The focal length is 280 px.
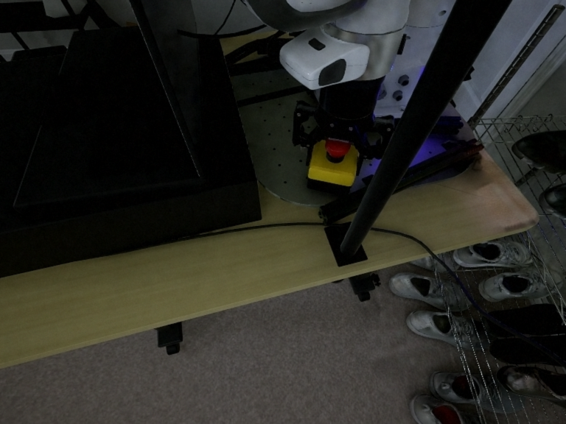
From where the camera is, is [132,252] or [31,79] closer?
[132,252]

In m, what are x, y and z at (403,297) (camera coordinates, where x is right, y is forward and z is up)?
(0.491, 1.159, -0.347)

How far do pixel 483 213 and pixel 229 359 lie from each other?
95.3 cm

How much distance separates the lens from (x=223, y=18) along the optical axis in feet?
6.053

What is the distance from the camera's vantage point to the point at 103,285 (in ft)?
1.345

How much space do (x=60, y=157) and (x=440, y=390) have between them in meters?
1.201

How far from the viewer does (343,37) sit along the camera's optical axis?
0.281 metres

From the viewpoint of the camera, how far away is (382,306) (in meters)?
1.143

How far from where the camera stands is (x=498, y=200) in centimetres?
48.9

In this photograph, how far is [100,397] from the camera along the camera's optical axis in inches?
39.10

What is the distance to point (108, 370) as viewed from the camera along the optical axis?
103.4cm

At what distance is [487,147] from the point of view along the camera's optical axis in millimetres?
1345

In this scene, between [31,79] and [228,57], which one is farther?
[228,57]

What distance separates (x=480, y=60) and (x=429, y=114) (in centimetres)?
158.9

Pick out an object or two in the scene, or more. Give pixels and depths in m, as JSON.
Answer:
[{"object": "black electronic equipment", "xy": [145, 83], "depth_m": 0.452}, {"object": "white trainer", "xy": [497, 288], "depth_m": 0.944}, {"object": "shoe", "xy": [516, 380], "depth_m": 0.829}]

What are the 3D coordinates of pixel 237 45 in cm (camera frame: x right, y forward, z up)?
(-11.6, 73.0, 42.9)

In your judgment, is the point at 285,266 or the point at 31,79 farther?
the point at 31,79

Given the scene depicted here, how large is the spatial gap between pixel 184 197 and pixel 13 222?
20.3cm
